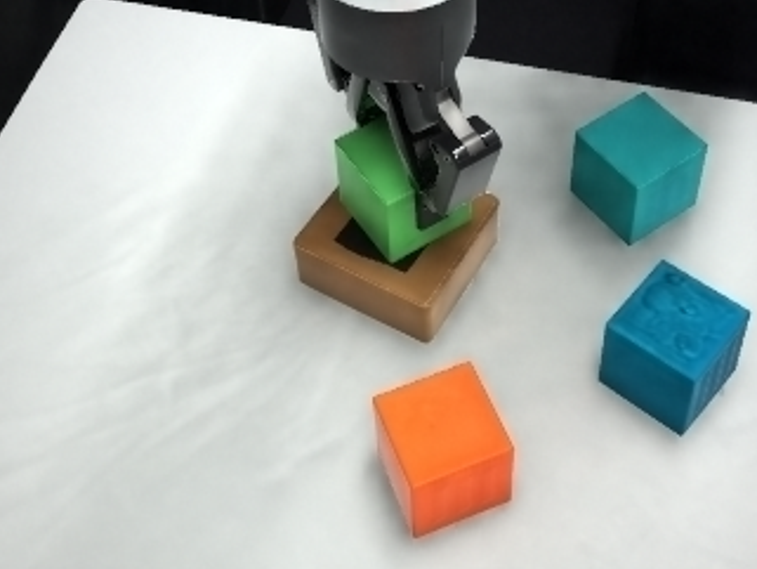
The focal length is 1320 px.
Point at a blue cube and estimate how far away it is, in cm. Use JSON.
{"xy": [694, 334], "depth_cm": 66.3}
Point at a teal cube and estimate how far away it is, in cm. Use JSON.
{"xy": [621, 180], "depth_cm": 74.2}
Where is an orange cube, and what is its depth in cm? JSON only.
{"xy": [420, 433], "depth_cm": 63.3}
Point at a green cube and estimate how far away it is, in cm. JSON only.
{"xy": [371, 154], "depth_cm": 70.4}
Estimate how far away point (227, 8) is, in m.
1.733
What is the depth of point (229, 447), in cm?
69.4
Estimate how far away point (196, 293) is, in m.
0.761
